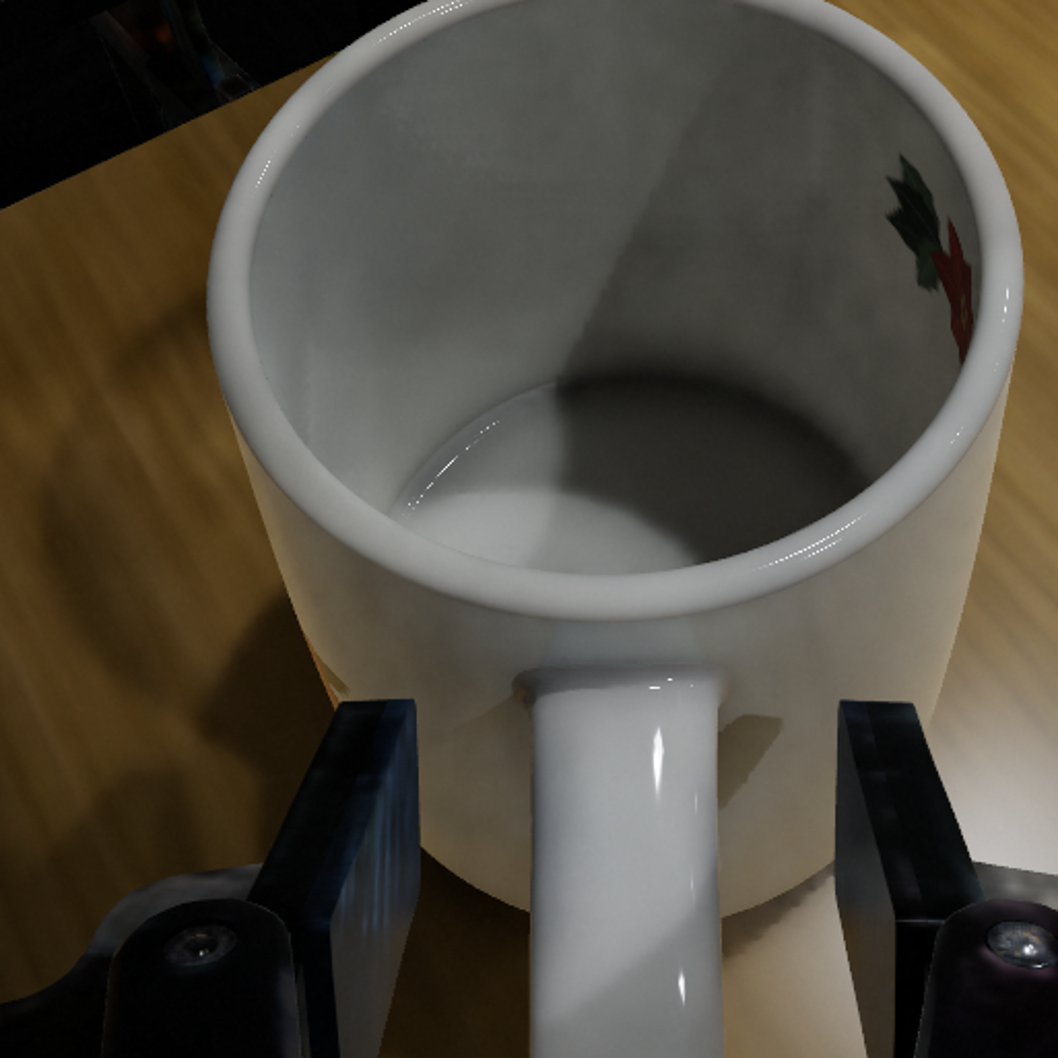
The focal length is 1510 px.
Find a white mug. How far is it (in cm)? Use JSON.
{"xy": [706, 467], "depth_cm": 25.9}
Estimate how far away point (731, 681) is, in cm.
15.3
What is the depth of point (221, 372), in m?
0.155
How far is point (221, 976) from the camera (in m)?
0.099
